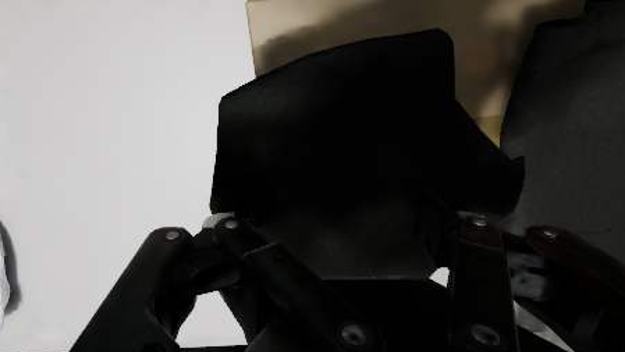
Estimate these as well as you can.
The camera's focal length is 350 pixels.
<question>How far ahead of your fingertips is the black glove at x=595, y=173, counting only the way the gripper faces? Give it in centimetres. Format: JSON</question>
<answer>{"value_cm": 2.7}</answer>
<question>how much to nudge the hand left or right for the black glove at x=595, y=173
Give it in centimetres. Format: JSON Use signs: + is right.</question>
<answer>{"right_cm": 15.4}</answer>
